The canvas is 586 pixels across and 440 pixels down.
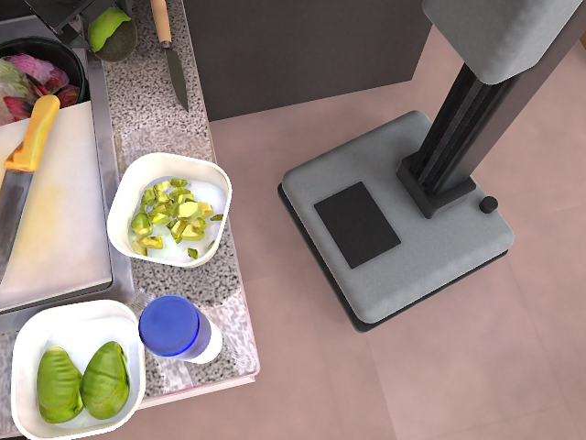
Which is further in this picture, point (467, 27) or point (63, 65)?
point (63, 65)

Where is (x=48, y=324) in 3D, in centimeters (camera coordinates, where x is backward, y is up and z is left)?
(-52.1, -11.7, 27.1)

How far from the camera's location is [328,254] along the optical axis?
123.8 centimetres

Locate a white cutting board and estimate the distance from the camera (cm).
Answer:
(59,227), 60.0 cm

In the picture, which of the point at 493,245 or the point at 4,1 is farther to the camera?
the point at 493,245

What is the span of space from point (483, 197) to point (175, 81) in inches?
36.72

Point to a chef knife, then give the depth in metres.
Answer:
(43, 121), 0.633 metres

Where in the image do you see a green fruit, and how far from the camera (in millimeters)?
(111, 19), 573 millimeters

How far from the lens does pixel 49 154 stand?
25.13 inches

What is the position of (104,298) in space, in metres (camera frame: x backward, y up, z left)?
(-0.554, -0.092, 0.222)

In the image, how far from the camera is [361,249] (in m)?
1.220

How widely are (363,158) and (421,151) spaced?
234mm

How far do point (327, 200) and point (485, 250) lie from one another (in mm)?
424

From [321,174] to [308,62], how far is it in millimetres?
375

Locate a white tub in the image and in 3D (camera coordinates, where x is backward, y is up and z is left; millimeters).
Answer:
(122, 234), at (-564, -17, 204)

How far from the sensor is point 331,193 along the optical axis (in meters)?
1.283

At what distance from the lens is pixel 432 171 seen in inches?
44.90

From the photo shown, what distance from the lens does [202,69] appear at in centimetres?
134.8

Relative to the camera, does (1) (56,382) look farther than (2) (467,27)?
No

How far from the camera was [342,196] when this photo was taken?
127.2 cm

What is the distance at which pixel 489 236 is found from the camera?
1.243 metres
